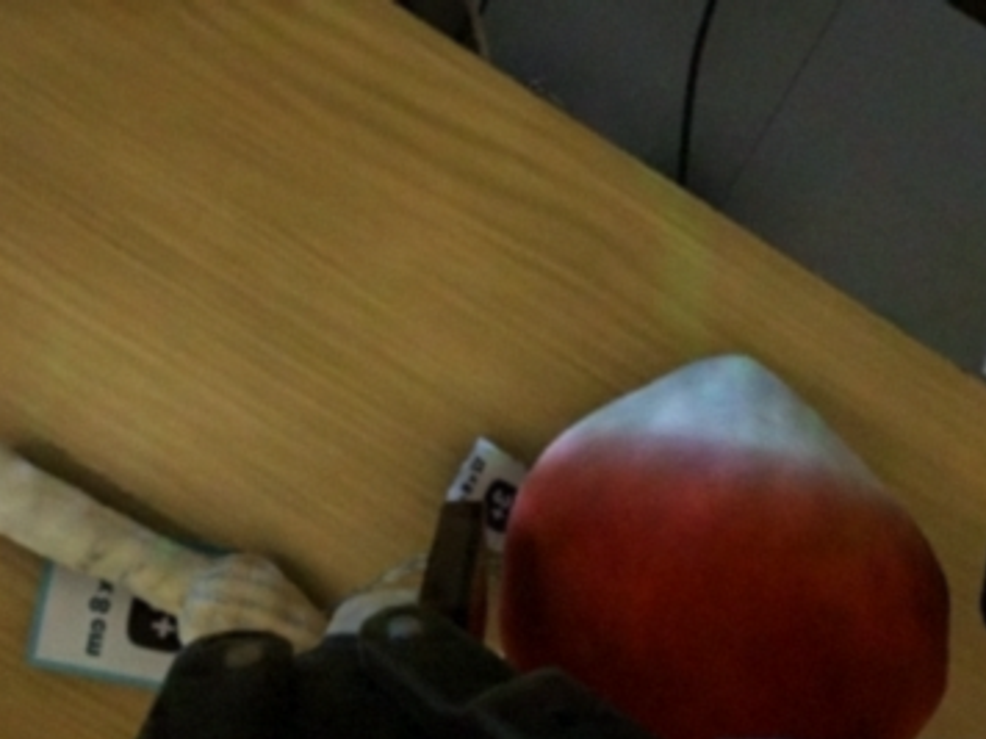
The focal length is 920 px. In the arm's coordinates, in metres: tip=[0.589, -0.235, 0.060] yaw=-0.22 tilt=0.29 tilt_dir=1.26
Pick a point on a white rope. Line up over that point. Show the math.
White rope: pixel (159, 571)
Spot straight below the gripper: (688, 497)
Offset right in the picture ≈ -0.110 m
Offset up in the picture ≈ -0.014 m
Picture right, in the arm's axes = (cos(yaw), sin(yaw)) = (cos(-0.22), sin(-0.22)) = (0.976, -0.218)
Picture up, in the arm's axes = (-sin(yaw), cos(yaw)) = (0.218, 0.976)
Move = offset right × picture right + offset up × picture up = -0.110 × (0.976, -0.218) + (-0.014) × (0.218, 0.976) = (-0.110, 0.010) m
Goal = tip + move = (0.589, -0.235) + (-0.110, 0.010) = (0.479, -0.225) m
Distance to move = √((-0.110)² + 0.010²) = 0.110 m
Lined up before the move (within 0.02 m)? 0.110 ≥ 0.02, so no
